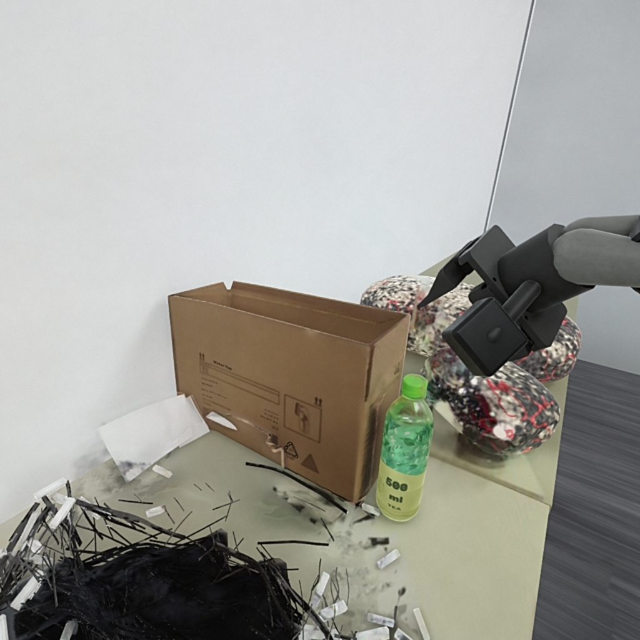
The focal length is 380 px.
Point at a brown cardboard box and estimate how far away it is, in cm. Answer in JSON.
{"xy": [267, 360], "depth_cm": 55.2}
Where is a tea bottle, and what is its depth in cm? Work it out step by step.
Pixel: (412, 420)
Endpoints: (381, 452), (427, 460)
Size in the image = sqrt((427 - 381)**2 + (460 - 452)**2) = 47 px
Real size ~ 6.0 cm
Distance = focal length * real size / size in the image = 380 * 6.0 / 47 = 48.5 cm
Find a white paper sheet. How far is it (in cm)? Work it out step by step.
Pixel: (140, 434)
Endpoints: (139, 408), (166, 453)
Size in the image = sqrt((166 - 139)**2 + (453 - 408)**2) = 52 px
Real size ~ 8.5 cm
Distance = focal length * real size / size in the image = 380 * 8.5 / 52 = 62.1 cm
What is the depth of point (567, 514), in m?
1.445
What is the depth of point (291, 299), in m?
0.650
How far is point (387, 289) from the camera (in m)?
1.011
